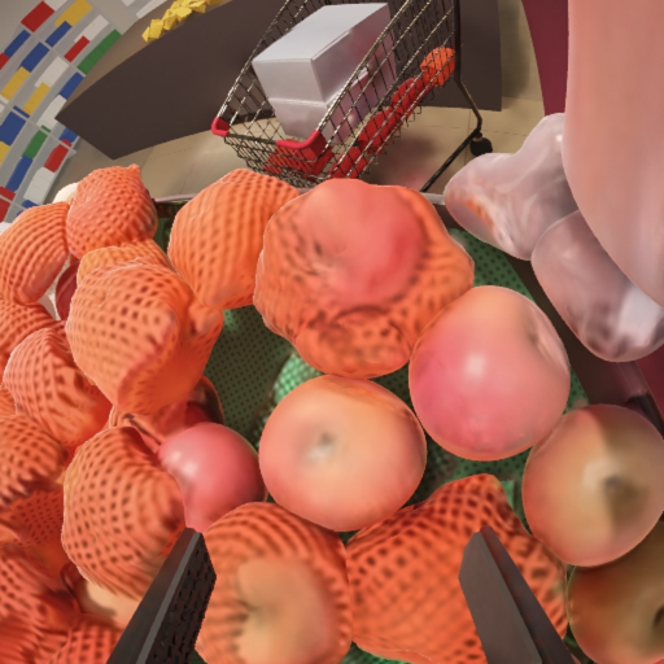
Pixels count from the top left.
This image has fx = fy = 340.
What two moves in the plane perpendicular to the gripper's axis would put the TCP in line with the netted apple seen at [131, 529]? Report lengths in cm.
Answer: 10.2 centimetres to the left, then 3.4 centimetres down
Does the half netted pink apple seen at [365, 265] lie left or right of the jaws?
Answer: right
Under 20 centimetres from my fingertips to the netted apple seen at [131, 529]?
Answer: yep
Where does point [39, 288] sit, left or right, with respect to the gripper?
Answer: left
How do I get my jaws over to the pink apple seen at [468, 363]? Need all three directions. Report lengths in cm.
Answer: 4.8 centimetres to the right, then 5.4 centimetres up, then 4.0 centimetres forward
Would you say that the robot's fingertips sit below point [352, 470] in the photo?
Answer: yep
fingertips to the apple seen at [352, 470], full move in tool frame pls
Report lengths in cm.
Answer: 0.6 centimetres to the right, then 0.6 centimetres up, then 4.7 centimetres forward
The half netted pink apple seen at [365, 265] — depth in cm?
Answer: around 14.8 centimetres
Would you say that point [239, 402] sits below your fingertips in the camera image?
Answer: nope
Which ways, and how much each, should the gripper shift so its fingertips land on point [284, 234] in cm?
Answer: 2.4 centimetres to the left, then 10.2 centimetres up, then 8.6 centimetres forward
